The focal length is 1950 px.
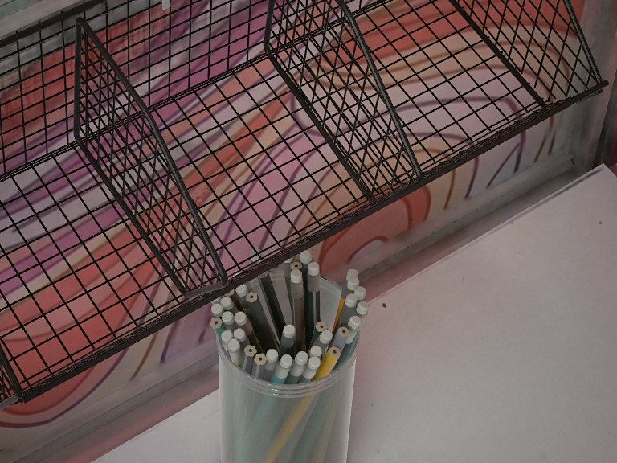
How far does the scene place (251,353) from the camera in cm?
108.6

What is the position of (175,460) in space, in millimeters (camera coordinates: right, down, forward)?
(-85, 146, 1247)

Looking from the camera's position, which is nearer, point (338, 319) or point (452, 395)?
point (338, 319)

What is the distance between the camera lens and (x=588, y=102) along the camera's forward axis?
55.18 inches

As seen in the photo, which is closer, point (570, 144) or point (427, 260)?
point (427, 260)

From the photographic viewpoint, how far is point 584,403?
1.281 metres

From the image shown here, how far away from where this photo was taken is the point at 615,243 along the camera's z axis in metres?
1.360

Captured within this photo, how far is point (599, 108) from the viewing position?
4.581 feet

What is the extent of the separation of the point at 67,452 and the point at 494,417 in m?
0.285

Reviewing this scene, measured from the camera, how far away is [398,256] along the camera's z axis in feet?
4.640

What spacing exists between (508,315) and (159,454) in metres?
0.256

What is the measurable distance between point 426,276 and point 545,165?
17.2cm

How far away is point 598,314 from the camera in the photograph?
1323 millimetres

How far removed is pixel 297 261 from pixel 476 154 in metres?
0.179

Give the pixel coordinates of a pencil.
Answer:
(310,374)

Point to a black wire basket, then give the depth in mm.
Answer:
[455, 162], 983 mm

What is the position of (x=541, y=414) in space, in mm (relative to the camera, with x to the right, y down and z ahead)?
(152, 119, 1275)

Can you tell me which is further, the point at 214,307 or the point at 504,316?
the point at 504,316

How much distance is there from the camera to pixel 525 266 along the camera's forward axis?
52.98 inches
